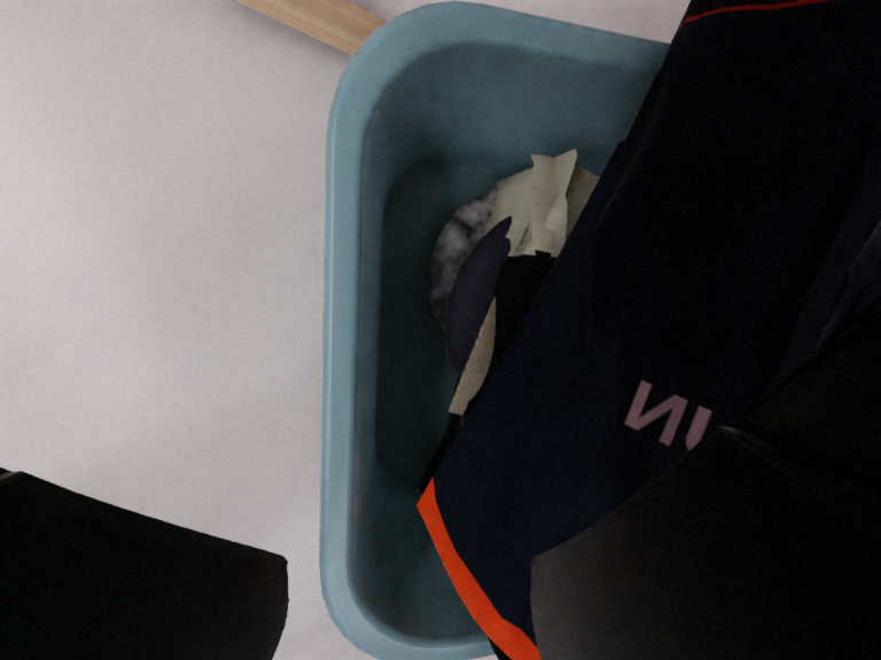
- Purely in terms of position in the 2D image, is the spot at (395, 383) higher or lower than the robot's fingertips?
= Higher.
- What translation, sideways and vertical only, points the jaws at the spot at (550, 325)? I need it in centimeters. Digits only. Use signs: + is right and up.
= 4.3, 2.8
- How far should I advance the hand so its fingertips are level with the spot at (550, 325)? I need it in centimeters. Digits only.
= 7.5
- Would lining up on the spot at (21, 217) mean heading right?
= No.
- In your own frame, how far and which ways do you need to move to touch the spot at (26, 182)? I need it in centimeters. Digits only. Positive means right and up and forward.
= -16.6, 8.1, 11.8
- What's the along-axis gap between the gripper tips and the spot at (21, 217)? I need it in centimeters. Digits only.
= 11.6
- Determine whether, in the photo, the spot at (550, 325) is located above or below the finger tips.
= Above.
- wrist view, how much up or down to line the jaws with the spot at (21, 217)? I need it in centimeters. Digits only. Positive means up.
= 6.7
